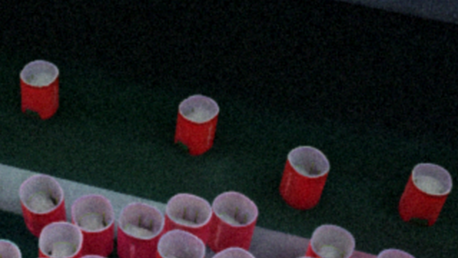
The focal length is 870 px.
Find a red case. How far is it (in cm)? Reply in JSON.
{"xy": [39, 212], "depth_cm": 57.0}
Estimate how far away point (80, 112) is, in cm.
69.8
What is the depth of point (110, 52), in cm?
75.2
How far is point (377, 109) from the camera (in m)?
0.716
